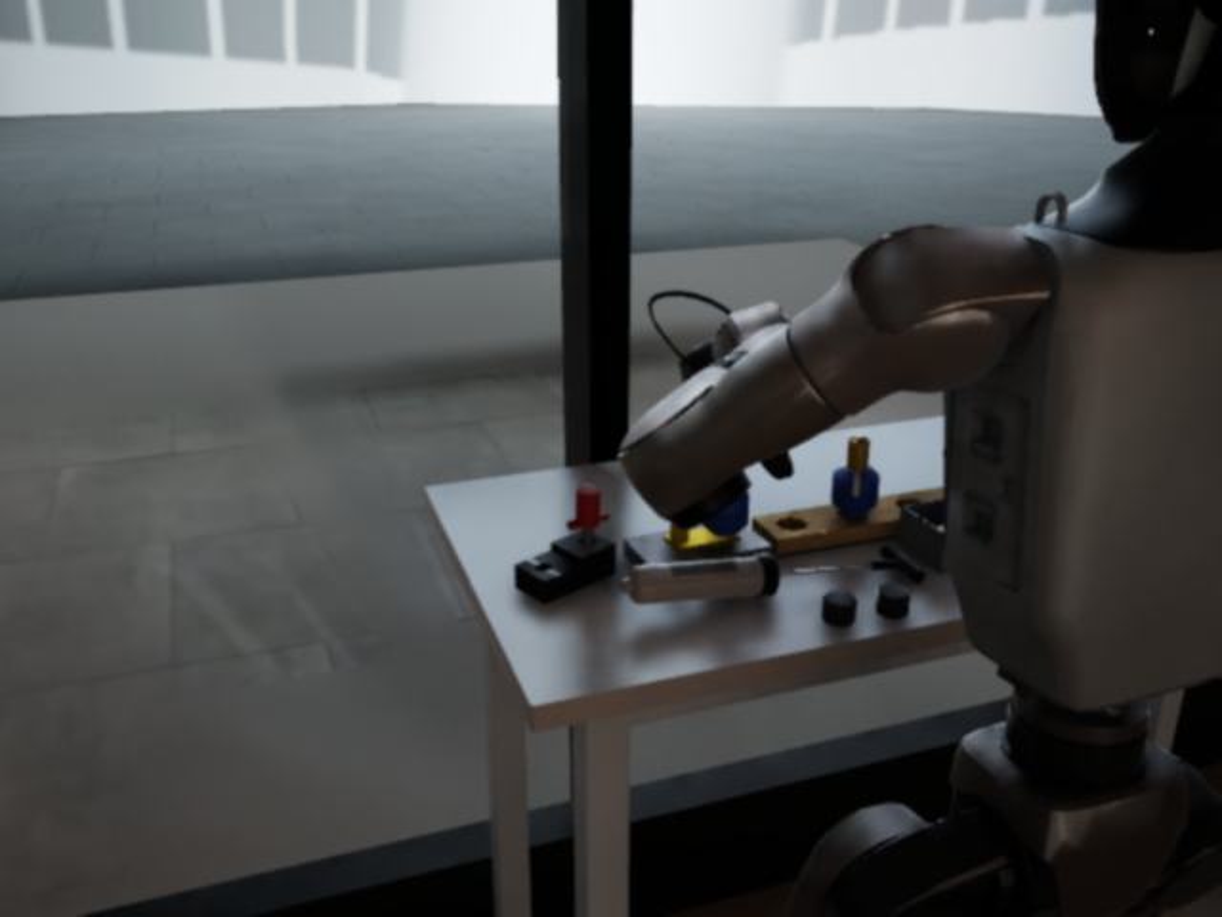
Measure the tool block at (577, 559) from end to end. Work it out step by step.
Actual size ≈ 10.1 cm
Endpoints: (515, 587), (614, 544)
Apparent size = √((614 - 515)² + (587 - 544)²) = 108 px
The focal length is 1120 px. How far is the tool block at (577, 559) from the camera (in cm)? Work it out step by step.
Depth = focal length × actual size / apparent size = 1120 × 10.1 / 108 = 104.7 cm
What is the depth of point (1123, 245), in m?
0.60
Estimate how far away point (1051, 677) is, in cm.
68.8
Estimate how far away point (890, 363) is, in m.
0.62
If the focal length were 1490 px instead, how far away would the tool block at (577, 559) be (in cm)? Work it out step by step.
Depth = focal length × actual size / apparent size = 1490 × 10.1 / 108 = 139.3 cm
